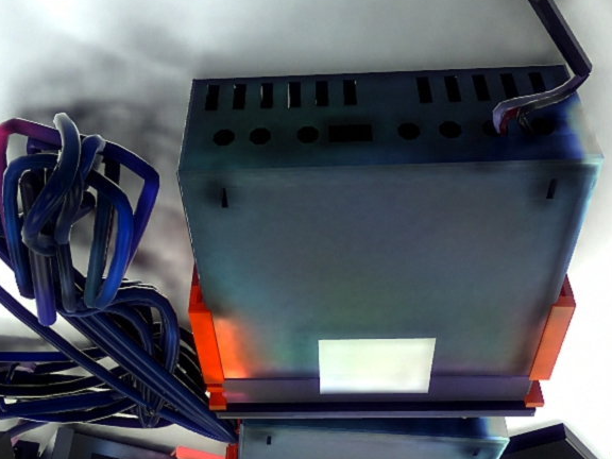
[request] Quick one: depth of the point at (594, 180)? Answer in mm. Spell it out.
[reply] One hundred thirty-two millimetres.
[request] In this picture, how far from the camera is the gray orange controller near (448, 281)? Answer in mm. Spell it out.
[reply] One hundred fifty-two millimetres.
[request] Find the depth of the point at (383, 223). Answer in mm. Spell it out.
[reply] One hundred forty millimetres.
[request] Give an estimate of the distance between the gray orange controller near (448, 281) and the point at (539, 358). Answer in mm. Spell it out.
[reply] Thirty-five millimetres.
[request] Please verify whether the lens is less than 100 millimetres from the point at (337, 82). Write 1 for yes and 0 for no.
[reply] 0
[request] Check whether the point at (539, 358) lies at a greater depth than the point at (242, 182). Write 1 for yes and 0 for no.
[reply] 1
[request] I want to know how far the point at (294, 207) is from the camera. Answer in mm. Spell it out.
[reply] One hundred thirty-seven millimetres.
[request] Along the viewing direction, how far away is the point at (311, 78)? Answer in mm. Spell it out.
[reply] One hundred forty-seven millimetres.
